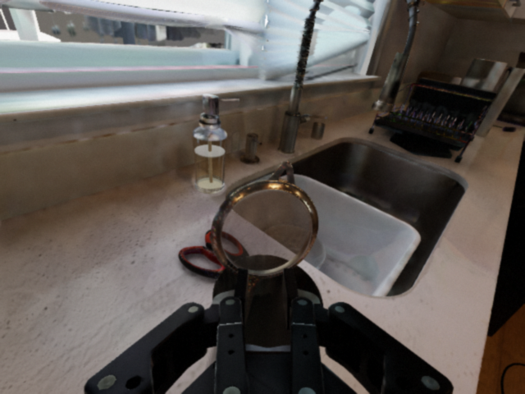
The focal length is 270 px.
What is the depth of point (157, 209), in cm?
50.5
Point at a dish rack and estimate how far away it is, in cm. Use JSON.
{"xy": [464, 109], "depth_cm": 113.4}
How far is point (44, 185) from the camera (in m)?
0.458
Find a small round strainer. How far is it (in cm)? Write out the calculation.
Location: (286, 222)
Edge pixels: (224, 266), (317, 212)
Apparent span = √((317 − 224)² + (266 − 212)²) = 108 px
Actual span ≈ 7.7 cm
Distance = focal length × actual span ÷ apparent span = 270 × 7.7 ÷ 108 = 19.2 cm
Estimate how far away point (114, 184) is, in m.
0.547
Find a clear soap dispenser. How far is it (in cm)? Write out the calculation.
Location: (212, 147)
Edge pixels: (202, 192), (219, 98)
Apparent span = √((219 − 202)² + (192 − 98)²) = 96 px
Actual span ≈ 18.9 cm
Distance = focal length × actual span ÷ apparent span = 270 × 18.9 ÷ 96 = 53.2 cm
